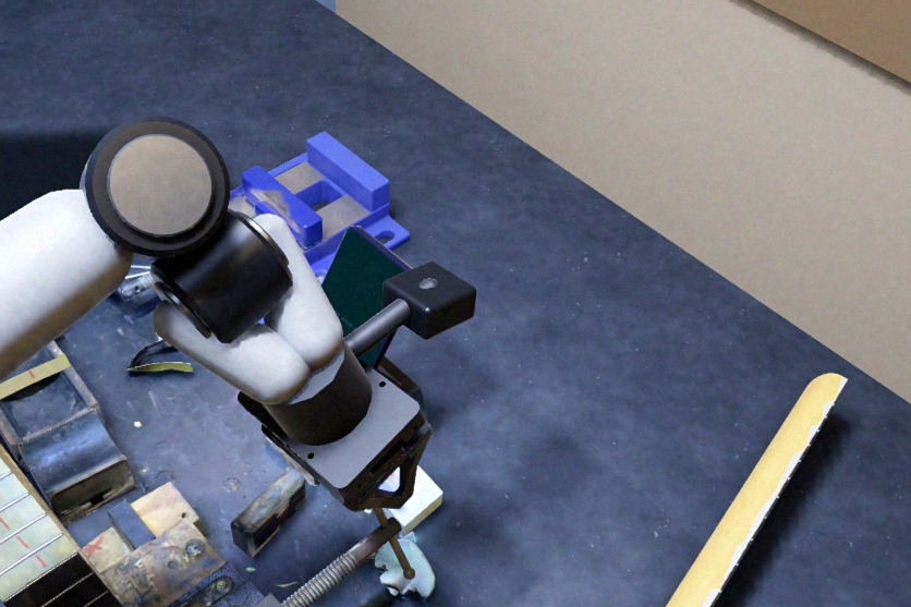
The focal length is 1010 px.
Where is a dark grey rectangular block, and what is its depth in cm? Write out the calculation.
Location: (252, 533)
Edge pixels: (236, 545), (303, 478)
Apparent size = √((303 − 236)² + (545 − 478)²) = 95 px
Actual size ≈ 7.0 cm
Depth = focal length × actual size / apparent size = 1010 × 7.0 / 95 = 74.4 cm
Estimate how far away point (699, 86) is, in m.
1.272
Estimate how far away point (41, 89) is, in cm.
110.9
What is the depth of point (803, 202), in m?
1.243
